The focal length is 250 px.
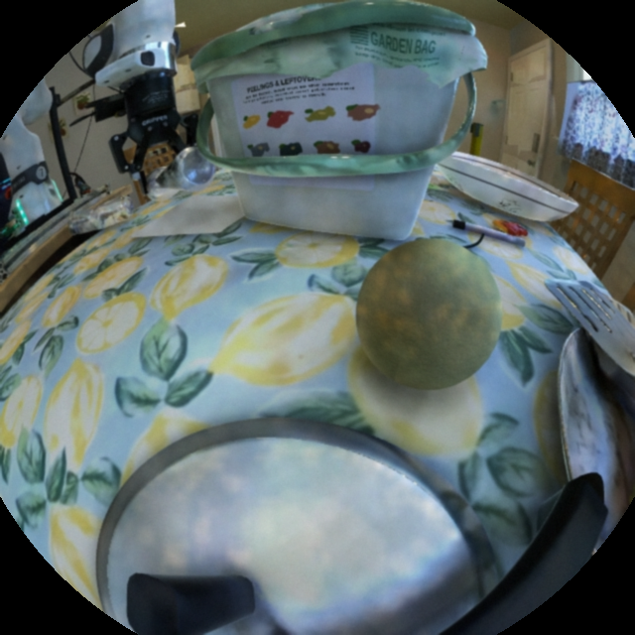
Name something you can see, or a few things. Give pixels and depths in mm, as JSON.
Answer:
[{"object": "yellowish-green ball", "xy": [430, 290], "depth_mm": 73}, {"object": "slotted spatula", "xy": [598, 338], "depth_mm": 89}, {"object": "white paper", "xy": [187, 215], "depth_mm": 313}, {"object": "large white bowl", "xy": [476, 180], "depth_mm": 294}, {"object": "white bin", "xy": [353, 135], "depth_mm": 157}, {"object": "chair", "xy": [568, 190], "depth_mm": 510}]

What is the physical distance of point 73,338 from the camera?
145 millimetres

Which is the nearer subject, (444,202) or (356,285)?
(356,285)

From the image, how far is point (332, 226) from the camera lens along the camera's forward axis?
229 mm

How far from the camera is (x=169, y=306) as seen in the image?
0.168 m

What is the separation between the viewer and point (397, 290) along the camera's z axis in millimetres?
80

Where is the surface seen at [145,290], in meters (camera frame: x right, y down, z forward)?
(-0.154, -0.024, 0.187)

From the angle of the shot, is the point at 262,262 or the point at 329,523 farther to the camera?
the point at 262,262

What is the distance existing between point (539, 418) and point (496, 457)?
0.040 metres

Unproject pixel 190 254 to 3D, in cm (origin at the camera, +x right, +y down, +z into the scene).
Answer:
(-13.0, -6.4, 22.8)

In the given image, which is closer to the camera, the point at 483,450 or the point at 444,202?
the point at 483,450

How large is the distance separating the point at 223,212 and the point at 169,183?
90mm

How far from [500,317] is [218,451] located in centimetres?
11.9

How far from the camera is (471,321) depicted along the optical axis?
0.070 metres

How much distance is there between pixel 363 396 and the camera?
0.369ft

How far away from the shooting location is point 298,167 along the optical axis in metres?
0.166

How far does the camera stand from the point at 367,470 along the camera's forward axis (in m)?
0.078

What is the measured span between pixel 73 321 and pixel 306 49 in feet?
1.002
